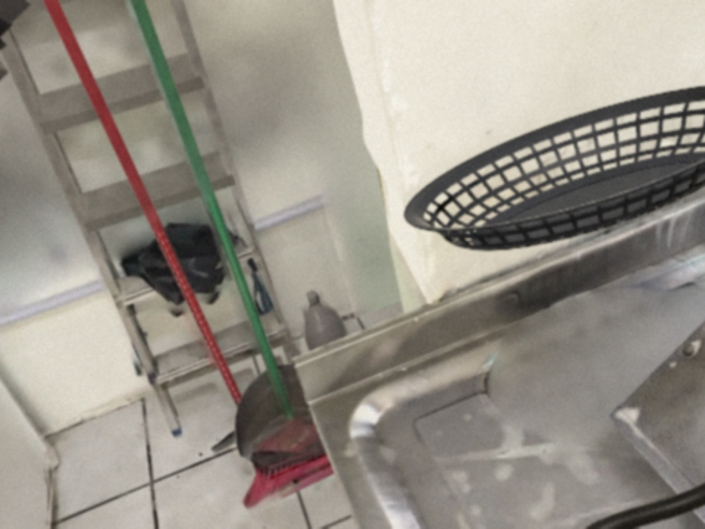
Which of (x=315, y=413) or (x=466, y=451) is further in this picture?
(x=315, y=413)

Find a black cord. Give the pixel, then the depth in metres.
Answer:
(639, 517), 0.316 metres

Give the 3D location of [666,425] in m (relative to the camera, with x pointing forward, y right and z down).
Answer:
(0.417, 0.193, 0.099)

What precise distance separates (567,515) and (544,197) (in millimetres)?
215

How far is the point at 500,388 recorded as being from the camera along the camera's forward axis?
0.552 metres

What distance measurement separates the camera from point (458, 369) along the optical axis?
573 millimetres

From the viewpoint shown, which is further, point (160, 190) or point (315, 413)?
point (160, 190)

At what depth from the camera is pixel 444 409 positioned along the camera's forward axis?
0.548 metres

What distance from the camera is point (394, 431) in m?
0.540

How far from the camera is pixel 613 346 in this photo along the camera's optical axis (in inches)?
22.19

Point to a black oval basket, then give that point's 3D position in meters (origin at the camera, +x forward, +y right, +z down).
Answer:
(557, 222), at (0.387, 0.117, -0.024)

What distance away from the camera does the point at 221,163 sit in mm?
1555

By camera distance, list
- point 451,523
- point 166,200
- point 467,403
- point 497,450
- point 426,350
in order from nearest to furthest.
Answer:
point 451,523, point 497,450, point 467,403, point 426,350, point 166,200

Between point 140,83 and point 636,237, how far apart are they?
1.128 metres

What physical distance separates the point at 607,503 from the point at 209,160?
4.182 ft

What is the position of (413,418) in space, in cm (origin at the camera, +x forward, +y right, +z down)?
(54.7, 4.9, 12.2)

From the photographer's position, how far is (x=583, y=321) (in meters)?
0.590

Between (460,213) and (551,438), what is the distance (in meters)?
0.180

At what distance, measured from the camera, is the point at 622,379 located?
0.533m
